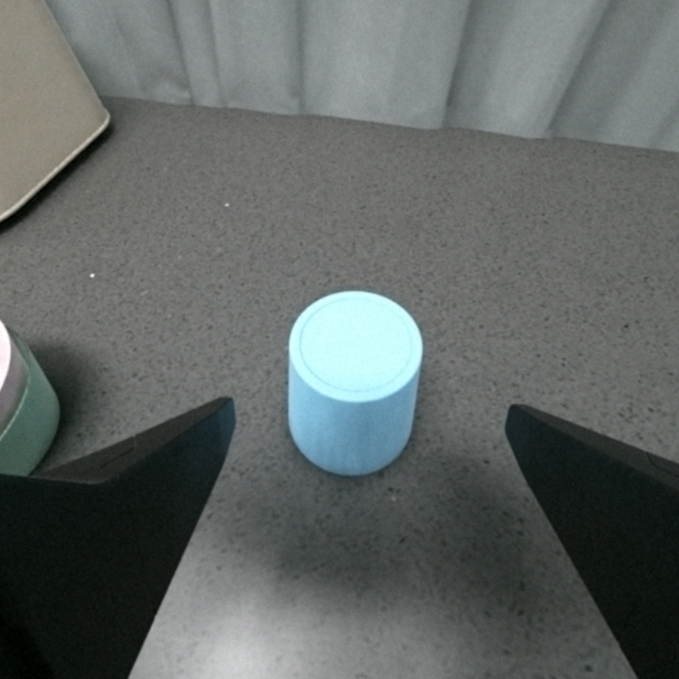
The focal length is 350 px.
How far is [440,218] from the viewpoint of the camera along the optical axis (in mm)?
315

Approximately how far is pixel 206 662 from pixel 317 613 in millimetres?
52

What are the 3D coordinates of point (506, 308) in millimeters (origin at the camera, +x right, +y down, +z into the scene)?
(120, -21, 258)

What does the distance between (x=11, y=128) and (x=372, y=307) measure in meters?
0.373

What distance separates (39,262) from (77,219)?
0.185ft

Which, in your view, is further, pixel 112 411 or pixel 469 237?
pixel 469 237

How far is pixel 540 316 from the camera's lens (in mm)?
254

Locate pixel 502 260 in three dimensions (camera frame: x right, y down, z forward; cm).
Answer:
(12.8, -6.1, 28.6)

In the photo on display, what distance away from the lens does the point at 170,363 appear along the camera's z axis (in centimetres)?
23.1

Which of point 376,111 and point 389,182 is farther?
point 376,111

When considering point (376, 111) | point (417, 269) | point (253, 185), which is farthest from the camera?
point (376, 111)

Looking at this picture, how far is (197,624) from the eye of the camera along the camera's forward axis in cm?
15.1

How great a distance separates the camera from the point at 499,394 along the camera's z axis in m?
0.220

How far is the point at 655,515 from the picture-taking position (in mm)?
63

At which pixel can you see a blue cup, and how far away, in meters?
(346, 385), 0.134 meters

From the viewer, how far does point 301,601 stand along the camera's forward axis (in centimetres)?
15.7

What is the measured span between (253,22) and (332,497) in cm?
45.9

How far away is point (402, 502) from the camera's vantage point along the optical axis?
0.183 m
